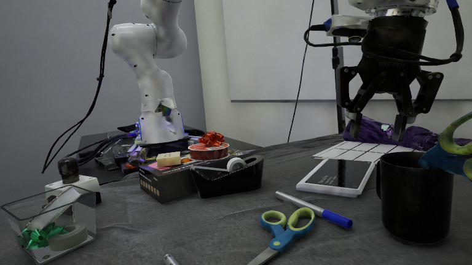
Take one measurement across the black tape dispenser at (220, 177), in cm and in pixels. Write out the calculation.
Actual span: about 14.4 cm
Edges: (194, 182), (262, 171)
Span in pixels = sqrt((262 - 194)^2 + (182 - 171)^2) = 69 px
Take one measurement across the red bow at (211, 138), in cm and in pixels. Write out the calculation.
Actual span: about 6.4 cm
Edges: (197, 138), (224, 138)
Span in pixels = 224 - 197 = 27 px
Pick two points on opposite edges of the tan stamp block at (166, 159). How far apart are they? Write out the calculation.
Actual span: about 5.7 cm
Edges: (156, 161), (181, 158)
Span in pixels = sqrt((181 - 156)^2 + (161 - 158)^2) = 25 px
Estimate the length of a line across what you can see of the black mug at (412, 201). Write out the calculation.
Actual span: about 12.7 cm
Edges: (410, 242), (416, 152)
Span in pixels = sqrt((416 - 410)^2 + (242 - 152)^2) = 90 px
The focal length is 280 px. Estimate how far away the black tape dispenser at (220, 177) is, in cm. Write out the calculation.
Depth = focal length * actual span / span in pixels = 280 * 14.4 / 69 = 58.4 cm
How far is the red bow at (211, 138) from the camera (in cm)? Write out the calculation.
Depth = focal length * actual span / span in pixels = 280 * 6.4 / 27 = 66.4 cm
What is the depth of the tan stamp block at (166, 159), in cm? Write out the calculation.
Depth = focal length * actual span / span in pixels = 280 * 5.7 / 25 = 63.8 cm
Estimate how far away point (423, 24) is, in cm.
35.7
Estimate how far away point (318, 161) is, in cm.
75.9
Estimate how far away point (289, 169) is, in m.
0.714
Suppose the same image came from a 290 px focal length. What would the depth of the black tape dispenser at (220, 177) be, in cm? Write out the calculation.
Depth = focal length * actual span / span in pixels = 290 * 14.4 / 69 = 60.5 cm
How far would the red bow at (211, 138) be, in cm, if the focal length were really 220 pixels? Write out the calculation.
Depth = focal length * actual span / span in pixels = 220 * 6.4 / 27 = 52.1 cm
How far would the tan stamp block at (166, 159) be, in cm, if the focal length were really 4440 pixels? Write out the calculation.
Depth = focal length * actual span / span in pixels = 4440 * 5.7 / 25 = 1012.3 cm
